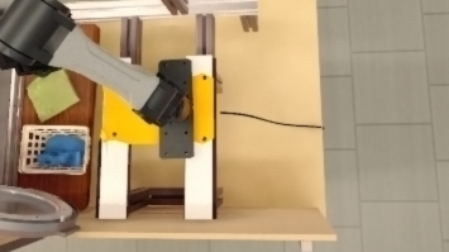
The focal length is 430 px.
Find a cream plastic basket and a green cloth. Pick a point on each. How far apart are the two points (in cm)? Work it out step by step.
Cream plastic basket: at (86, 156), depth: about 92.2 cm
Green cloth: at (57, 94), depth: about 100.7 cm
Offset in the image plane: about 16.2 cm
Depth offset = 100.7 - 92.2 = 8.5 cm
Distance = sqrt(offset in the image plane^2 + depth offset^2) = sqrt(16.2^2 + 8.5^2) = 18.3 cm
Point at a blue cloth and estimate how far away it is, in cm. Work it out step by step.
Location: (56, 156)
Edge pixels: (59, 165), (61, 135)
Apparent size = sqrt((61 - 59)^2 + (165 - 135)^2) = 30 px
True size: about 6.9 cm
Depth = focal length * true size / apparent size = 430 * 6.9 / 30 = 98.9 cm
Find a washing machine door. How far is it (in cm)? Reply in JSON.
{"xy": [23, 220], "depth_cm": 67.7}
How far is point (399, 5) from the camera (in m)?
1.836
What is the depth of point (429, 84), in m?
1.768
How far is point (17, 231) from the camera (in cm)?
65.9
